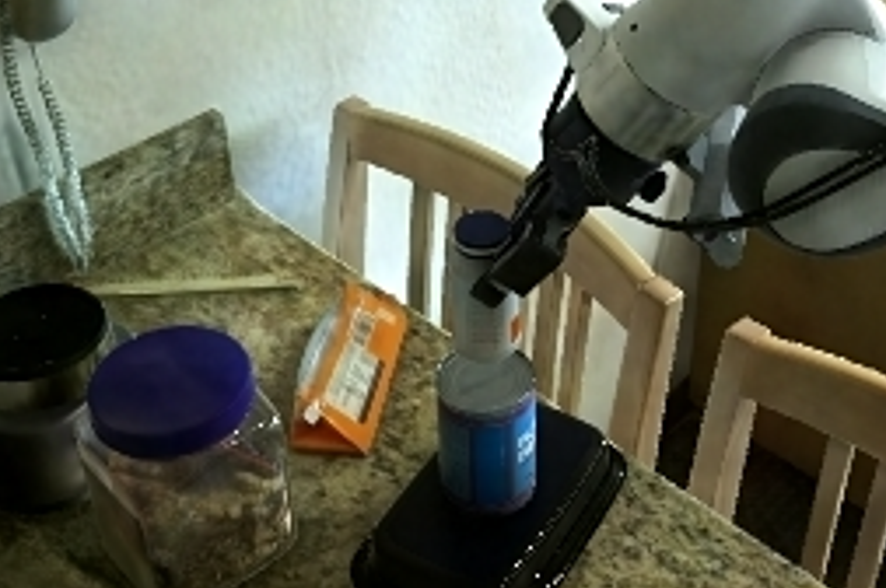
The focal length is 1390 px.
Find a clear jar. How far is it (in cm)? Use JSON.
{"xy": [222, 509], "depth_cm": 99.1}
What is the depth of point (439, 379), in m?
1.02
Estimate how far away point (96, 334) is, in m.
1.10
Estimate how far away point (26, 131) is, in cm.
121.5
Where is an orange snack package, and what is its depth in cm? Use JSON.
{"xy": [365, 365], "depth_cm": 121.8}
